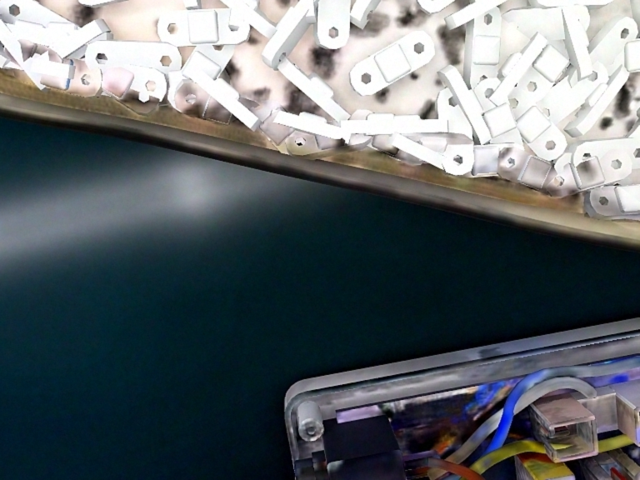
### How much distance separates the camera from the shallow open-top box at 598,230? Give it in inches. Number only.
6.0

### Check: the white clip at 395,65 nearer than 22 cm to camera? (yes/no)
yes

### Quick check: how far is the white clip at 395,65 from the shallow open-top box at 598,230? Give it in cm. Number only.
6.1

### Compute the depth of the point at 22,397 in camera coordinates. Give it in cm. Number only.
18.3

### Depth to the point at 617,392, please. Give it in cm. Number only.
17.4

